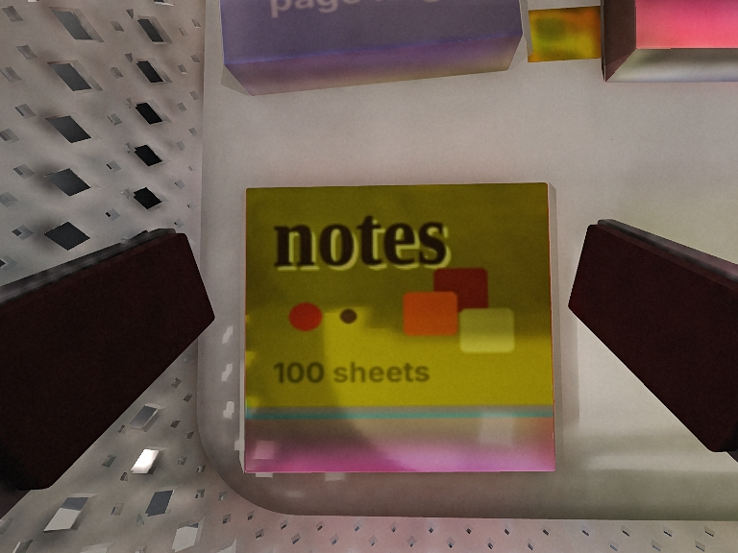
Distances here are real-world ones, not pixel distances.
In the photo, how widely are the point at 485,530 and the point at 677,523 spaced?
0.057 meters

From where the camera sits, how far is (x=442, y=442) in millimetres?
75

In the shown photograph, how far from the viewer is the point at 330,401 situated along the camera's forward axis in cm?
8.0

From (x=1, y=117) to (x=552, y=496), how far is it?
157mm

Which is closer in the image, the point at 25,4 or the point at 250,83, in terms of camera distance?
the point at 25,4

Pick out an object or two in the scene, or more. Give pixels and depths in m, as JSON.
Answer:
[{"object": "yellow note pack", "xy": [472, 330], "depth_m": 0.074}]

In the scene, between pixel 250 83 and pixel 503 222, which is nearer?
pixel 503 222

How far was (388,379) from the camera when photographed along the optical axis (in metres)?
0.078

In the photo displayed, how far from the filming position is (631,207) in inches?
3.13

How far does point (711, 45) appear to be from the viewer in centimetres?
6.5

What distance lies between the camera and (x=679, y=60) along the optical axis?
0.228 ft

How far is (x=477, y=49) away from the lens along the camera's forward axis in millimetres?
79

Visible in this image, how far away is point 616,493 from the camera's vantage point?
78mm

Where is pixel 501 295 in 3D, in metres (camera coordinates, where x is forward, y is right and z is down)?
(0.073, 0.036, 0.005)

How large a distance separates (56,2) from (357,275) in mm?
86

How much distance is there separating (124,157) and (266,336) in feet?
0.187

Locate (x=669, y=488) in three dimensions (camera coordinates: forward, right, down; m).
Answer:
(0.075, 0.091, 0.064)
